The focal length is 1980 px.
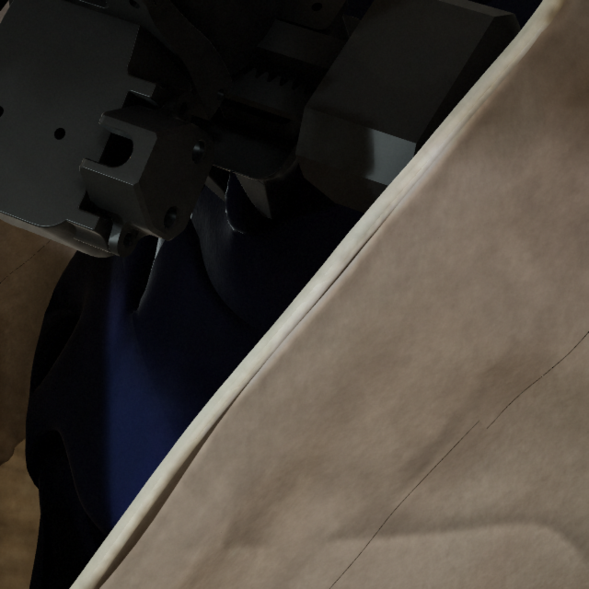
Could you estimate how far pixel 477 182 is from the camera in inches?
18.69

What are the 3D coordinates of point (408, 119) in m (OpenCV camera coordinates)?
(0.029, -0.044, 0.502)

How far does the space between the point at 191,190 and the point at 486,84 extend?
3.18 inches

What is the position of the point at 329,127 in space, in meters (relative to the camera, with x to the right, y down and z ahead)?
(0.009, -0.043, 0.509)

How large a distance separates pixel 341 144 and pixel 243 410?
0.273ft

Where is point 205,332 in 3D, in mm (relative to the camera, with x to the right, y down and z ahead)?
(-29, 13, 655)

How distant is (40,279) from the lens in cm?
79.9

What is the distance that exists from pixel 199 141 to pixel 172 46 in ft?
0.082

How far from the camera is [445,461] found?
0.504 m

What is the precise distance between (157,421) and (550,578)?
0.182m

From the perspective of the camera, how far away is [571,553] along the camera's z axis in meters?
0.533

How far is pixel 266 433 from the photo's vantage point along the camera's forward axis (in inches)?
18.42

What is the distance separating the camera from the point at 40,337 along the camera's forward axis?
2.501 ft

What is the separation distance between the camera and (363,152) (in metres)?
0.506

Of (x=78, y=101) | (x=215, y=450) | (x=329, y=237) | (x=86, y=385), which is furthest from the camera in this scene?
(x=86, y=385)

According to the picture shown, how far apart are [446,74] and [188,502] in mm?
131

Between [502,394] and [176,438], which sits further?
[176,438]

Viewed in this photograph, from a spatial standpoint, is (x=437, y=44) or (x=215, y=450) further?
(x=437, y=44)

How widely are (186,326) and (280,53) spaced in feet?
0.501

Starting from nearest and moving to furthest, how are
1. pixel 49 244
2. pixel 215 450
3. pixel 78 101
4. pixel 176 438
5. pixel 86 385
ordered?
pixel 215 450
pixel 78 101
pixel 176 438
pixel 86 385
pixel 49 244

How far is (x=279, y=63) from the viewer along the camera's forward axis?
0.536 meters

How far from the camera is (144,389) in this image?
677mm

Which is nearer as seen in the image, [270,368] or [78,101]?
[270,368]
